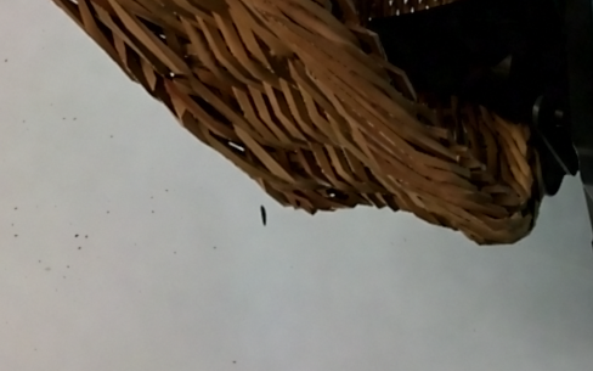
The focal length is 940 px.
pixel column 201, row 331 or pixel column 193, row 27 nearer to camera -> pixel column 193, row 27
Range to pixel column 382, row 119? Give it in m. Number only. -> 0.211
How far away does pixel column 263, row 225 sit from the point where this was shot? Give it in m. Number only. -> 0.432
